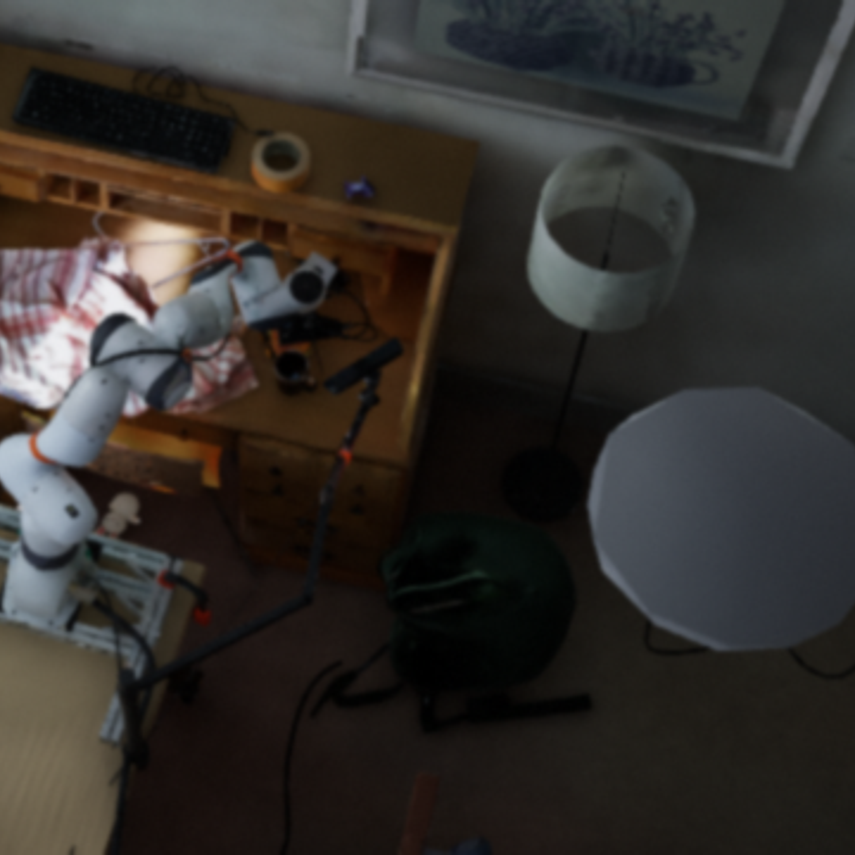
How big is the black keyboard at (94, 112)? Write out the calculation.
Actual size ≈ 45.5 cm
Endpoints: (21, 94), (230, 148)
Apparent size = √((230 − 21)² + (148 − 94)²) = 216 px
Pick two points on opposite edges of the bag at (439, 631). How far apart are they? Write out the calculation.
Actual size ≈ 51.4 cm
Endpoints: (424, 513), (452, 723)
Apparent size = √((452 − 424)² + (723 − 513)²) = 212 px
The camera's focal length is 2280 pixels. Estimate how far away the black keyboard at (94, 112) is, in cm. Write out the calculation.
Depth = focal length × actual size / apparent size = 2280 × 45.5 / 216 = 480.3 cm
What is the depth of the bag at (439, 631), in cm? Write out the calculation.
Depth = focal length × actual size / apparent size = 2280 × 51.4 / 212 = 552.8 cm
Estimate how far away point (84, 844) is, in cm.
448.9
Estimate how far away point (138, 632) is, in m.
4.631
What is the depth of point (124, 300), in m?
4.980
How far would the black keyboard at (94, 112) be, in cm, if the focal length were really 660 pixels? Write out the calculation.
Depth = focal length × actual size / apparent size = 660 × 45.5 / 216 = 139.0 cm
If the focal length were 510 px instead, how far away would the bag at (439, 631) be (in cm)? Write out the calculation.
Depth = focal length × actual size / apparent size = 510 × 51.4 / 212 = 123.7 cm
